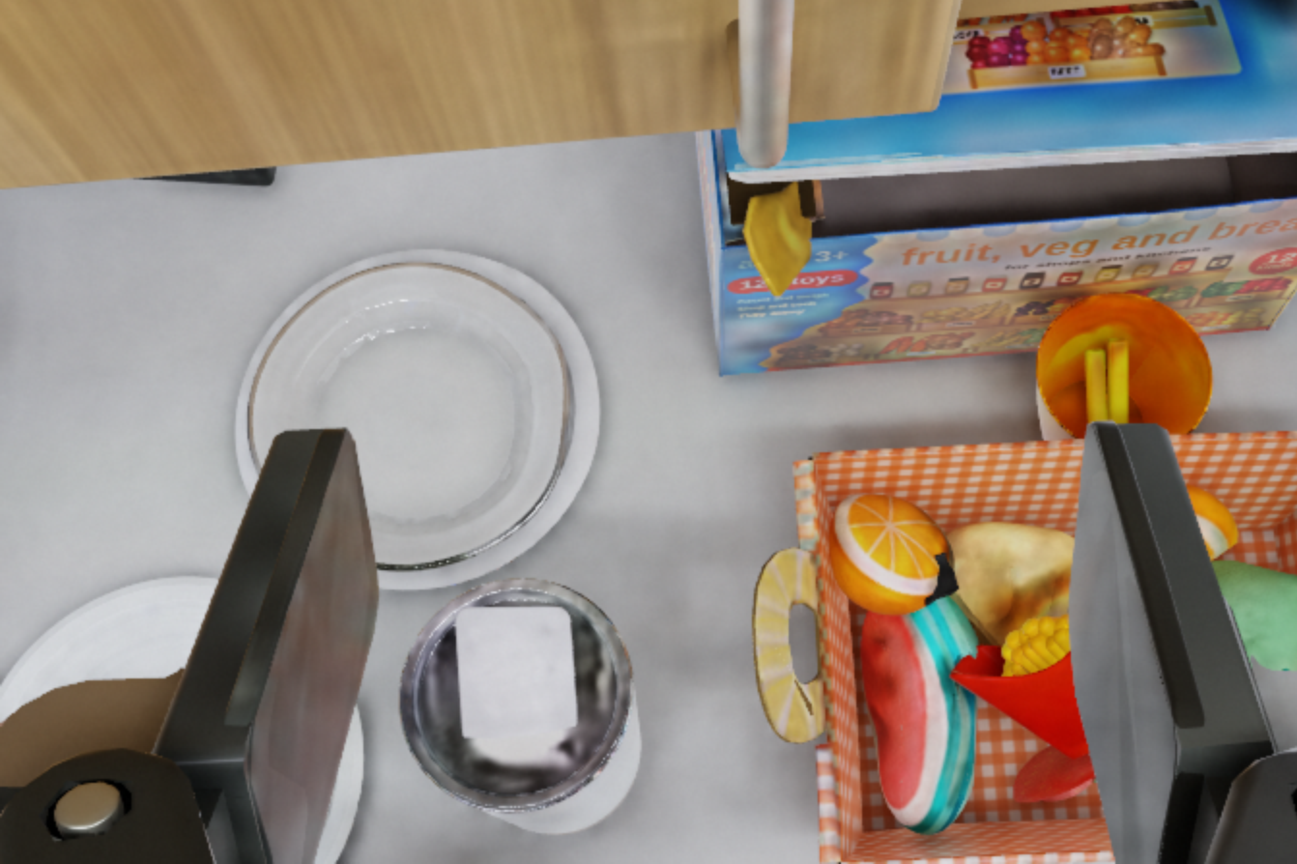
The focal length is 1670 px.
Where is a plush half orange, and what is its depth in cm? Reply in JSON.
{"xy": [899, 542], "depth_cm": 72.9}
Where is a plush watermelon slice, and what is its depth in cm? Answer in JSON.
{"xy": [938, 779], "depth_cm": 71.8}
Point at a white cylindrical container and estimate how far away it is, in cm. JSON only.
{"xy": [623, 760], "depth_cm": 66.4}
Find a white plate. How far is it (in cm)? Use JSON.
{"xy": [538, 298], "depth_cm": 84.2}
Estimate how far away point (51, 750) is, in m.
0.112
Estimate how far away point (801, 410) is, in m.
0.837
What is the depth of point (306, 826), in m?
0.125
